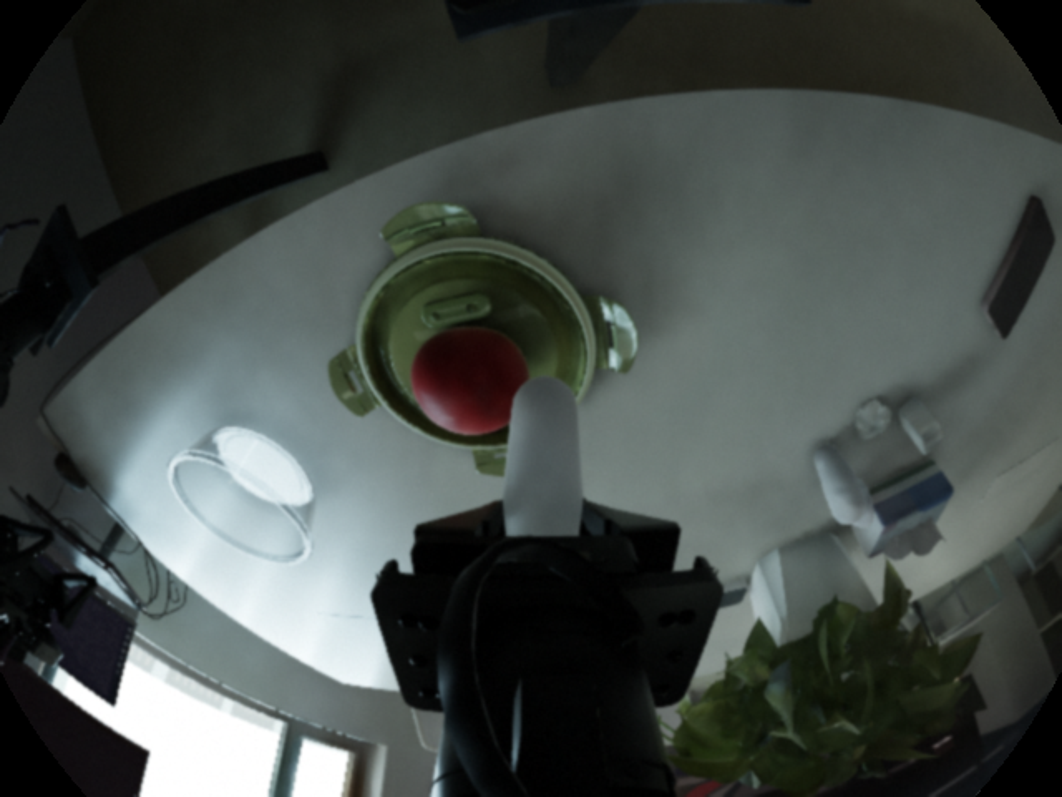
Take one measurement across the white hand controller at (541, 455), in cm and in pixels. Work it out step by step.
Physical size ≈ 3.1 cm
Edges: (506, 455), (580, 455)
Size in pixels = 580 - 506 = 74 px
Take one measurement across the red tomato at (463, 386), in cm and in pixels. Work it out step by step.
Physical size ≈ 6.2 cm
Edges: (446, 428), (488, 329)
Size in pixels = √((488 - 446)² + (428 - 329)²) = 108 px
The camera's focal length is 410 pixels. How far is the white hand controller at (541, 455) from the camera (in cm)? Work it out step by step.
Distance from the camera = focal length · physical size / size in pixels = 410 · 3.1 / 74 = 17.2 cm
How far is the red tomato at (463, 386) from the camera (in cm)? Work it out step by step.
Distance from the camera = focal length · physical size / size in pixels = 410 · 6.2 / 108 = 23.5 cm
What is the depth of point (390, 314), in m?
0.254
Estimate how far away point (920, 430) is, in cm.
26.4
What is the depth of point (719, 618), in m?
0.572
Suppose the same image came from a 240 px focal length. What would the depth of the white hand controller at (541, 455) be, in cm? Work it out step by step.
Distance from the camera = focal length · physical size / size in pixels = 240 · 3.1 / 74 = 10.1 cm
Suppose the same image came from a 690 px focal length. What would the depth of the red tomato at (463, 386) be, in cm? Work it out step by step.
Distance from the camera = focal length · physical size / size in pixels = 690 · 6.2 / 108 = 39.6 cm
